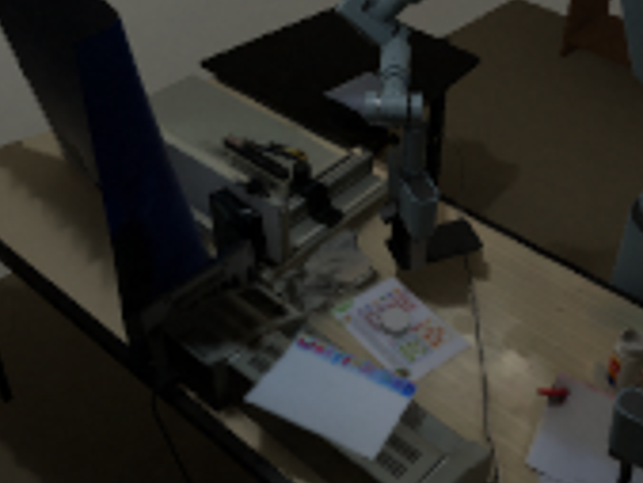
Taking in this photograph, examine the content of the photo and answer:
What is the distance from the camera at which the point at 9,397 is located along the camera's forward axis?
7.810 feet

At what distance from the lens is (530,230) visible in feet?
9.318

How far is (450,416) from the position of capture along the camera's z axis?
56.43 inches

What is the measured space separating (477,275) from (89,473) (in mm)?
1117

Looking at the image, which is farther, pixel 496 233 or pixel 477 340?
pixel 496 233

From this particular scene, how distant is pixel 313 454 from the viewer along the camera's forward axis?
1.329 meters

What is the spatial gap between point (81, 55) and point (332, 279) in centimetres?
68.2

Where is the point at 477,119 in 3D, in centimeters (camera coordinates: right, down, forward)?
(61.5, -47.9, 332.4)

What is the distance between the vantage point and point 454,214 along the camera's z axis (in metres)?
1.802

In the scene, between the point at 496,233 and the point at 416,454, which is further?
the point at 496,233

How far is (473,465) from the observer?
1257 millimetres

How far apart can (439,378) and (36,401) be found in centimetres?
129.6

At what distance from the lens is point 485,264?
1.691 m

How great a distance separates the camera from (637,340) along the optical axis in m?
1.431

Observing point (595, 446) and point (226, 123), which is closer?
point (595, 446)

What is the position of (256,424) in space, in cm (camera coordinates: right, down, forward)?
(-9.5, 27.9, 142.2)

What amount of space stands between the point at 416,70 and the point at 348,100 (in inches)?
11.82
